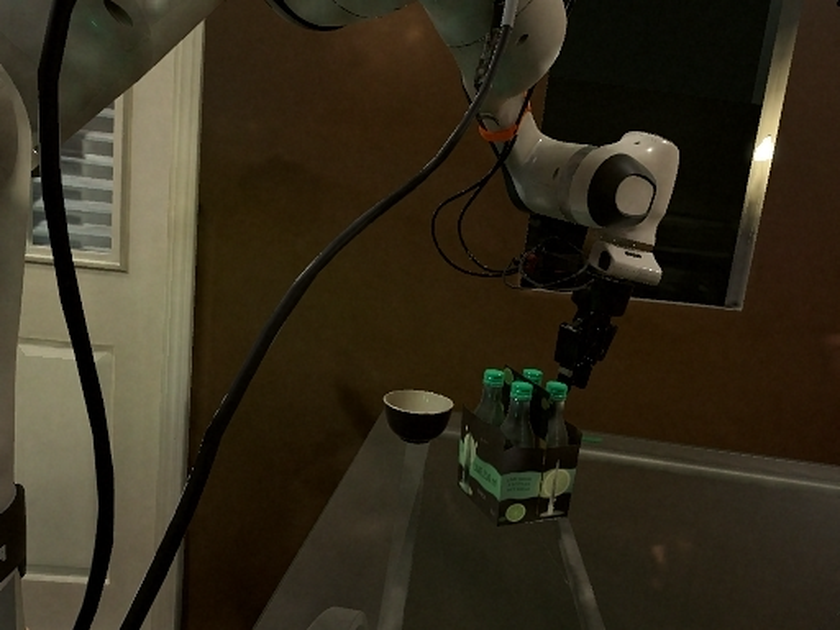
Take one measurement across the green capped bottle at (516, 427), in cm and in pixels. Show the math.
Actual span ≈ 5.7 cm
Edges: (514, 397), (518, 446)
Span in the image = sqrt((518 - 514)^2 + (446 - 397)^2) = 49 px
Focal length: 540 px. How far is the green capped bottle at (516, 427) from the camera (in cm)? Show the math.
Depth = focal length * actual span / span in the image = 540 * 5.7 / 49 = 62.8 cm
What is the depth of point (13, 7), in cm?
27.1
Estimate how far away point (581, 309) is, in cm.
73.6
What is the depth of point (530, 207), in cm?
72.0
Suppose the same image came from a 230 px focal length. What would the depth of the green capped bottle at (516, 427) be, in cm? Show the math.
Depth = focal length * actual span / span in the image = 230 * 5.7 / 49 = 26.8 cm
